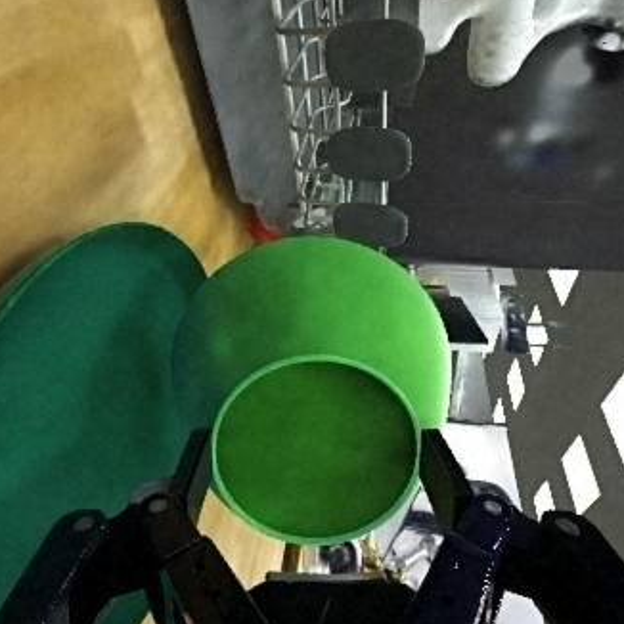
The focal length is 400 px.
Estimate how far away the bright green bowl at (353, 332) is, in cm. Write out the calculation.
Actual span ≈ 13.7 cm
Opposite edges: (311, 235), (311, 545)
Apparent span = 545 - 235 = 310 px
Distance from the camera = focal length * actual span / apparent span = 400 * 13.7 / 310 = 17.7 cm
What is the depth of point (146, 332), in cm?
21.3
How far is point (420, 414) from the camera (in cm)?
16.1
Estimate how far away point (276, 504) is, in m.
0.168
